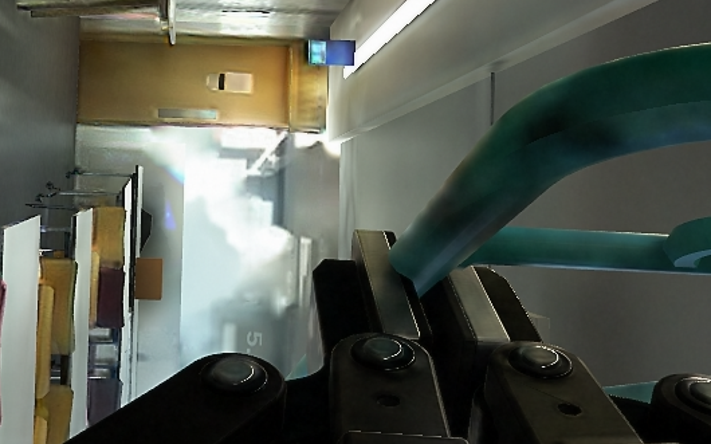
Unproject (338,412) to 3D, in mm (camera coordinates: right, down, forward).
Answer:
(-2, 20, 109)

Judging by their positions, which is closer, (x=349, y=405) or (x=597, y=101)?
(x=597, y=101)

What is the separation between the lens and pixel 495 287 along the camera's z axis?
155 millimetres

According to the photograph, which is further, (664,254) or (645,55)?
(664,254)

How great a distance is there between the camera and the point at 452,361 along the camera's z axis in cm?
13.6

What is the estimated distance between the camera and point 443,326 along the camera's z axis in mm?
142

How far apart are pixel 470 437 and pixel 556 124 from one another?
5.0cm

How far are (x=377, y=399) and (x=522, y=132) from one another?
0.035 meters

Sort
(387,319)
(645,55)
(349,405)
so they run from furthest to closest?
(387,319), (349,405), (645,55)

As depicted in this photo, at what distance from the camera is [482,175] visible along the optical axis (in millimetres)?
106

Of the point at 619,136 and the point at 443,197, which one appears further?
the point at 443,197

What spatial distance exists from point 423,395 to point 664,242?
49 millimetres

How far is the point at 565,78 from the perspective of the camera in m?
0.094

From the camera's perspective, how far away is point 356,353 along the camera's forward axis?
0.393 feet

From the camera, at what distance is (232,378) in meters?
0.112

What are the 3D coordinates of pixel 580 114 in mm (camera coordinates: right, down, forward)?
(20, -10, 91)

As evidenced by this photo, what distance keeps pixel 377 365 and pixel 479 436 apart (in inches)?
0.66

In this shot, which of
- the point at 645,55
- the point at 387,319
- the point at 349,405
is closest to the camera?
the point at 645,55

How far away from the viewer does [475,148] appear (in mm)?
108

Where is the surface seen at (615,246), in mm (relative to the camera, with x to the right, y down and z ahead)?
(35, 3, 142)

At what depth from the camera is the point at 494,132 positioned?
0.102 m
